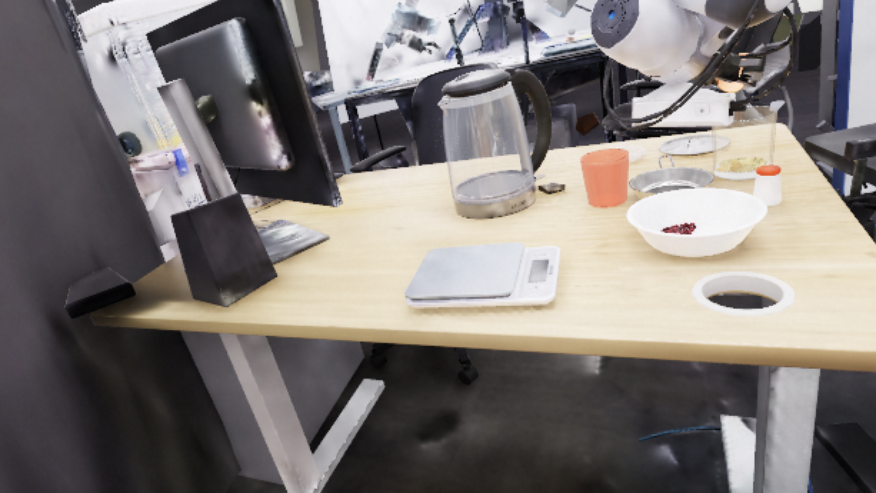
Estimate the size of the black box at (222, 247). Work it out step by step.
Physical span ≈ 17.3 cm
Opposite edges: (207, 202), (239, 299)
Span in the image = √((239 − 207)² + (299 − 202)²) = 102 px
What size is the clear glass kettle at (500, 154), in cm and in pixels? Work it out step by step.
Physical span ≈ 25.5 cm
Opposite edges: (489, 70), (509, 215)
Span in the image = √((509 − 489)² + (215 − 70)²) = 146 px
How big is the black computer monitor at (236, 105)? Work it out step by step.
Physical span ≈ 36.5 cm
Opposite edges: (206, 6), (265, 197)
Span in the image = √((265 − 206)² + (197 − 6)²) = 200 px
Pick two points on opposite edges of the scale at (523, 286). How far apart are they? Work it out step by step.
Physical span ≈ 19.9 cm
Opposite edges: (413, 276), (558, 273)
Span in the image = √((558 − 413)² + (276 − 273)²) = 145 px
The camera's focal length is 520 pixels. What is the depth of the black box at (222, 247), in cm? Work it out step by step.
Distance from the camera = focal length × physical span / span in the image = 520 × 17.3 / 102 = 88.2 cm
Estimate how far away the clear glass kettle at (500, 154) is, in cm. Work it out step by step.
Distance from the camera = focal length × physical span / span in the image = 520 × 25.5 / 146 = 90.8 cm
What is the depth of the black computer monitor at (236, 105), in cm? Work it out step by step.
Distance from the camera = focal length × physical span / span in the image = 520 × 36.5 / 200 = 94.9 cm
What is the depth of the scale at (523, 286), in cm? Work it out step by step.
Distance from the camera = focal length × physical span / span in the image = 520 × 19.9 / 145 = 71.4 cm
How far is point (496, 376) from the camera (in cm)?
169.8
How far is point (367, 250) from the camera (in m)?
0.963
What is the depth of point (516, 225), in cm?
90.3
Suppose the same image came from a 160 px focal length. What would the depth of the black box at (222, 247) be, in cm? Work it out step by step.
Distance from the camera = focal length × physical span / span in the image = 160 × 17.3 / 102 = 27.1 cm
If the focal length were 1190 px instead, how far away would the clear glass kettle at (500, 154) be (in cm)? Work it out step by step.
Distance from the camera = focal length × physical span / span in the image = 1190 × 25.5 / 146 = 207.8 cm
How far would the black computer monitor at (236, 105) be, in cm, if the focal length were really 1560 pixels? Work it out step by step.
Distance from the camera = focal length × physical span / span in the image = 1560 × 36.5 / 200 = 284.7 cm
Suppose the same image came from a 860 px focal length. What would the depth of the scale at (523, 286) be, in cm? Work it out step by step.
Distance from the camera = focal length × physical span / span in the image = 860 × 19.9 / 145 = 118.0 cm
